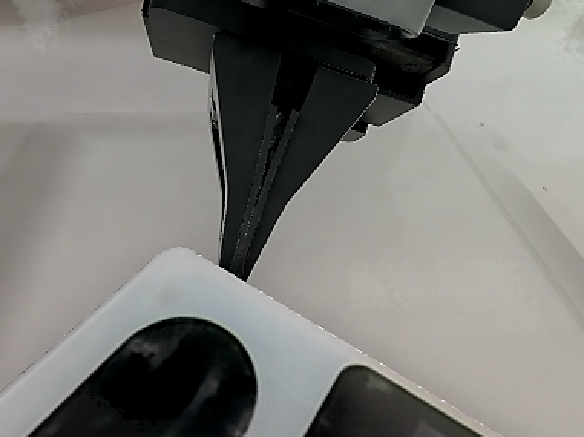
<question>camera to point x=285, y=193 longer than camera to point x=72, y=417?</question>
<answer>Yes.</answer>
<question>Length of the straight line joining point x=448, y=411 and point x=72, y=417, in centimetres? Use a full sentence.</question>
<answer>Going straight from point x=448, y=411 to point x=72, y=417 covers 10.4 centimetres.</answer>
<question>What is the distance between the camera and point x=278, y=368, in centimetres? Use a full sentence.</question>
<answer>From the look of it, point x=278, y=368 is 10.6 centimetres from the camera.</answer>
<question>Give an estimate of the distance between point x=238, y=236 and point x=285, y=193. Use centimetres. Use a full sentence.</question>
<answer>A straight line from point x=238, y=236 to point x=285, y=193 would be 2.3 centimetres long.</answer>
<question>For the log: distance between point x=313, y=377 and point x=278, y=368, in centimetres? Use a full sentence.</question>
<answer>Point x=313, y=377 and point x=278, y=368 are 1.1 centimetres apart.</answer>
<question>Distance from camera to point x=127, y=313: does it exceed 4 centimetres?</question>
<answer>Yes.</answer>
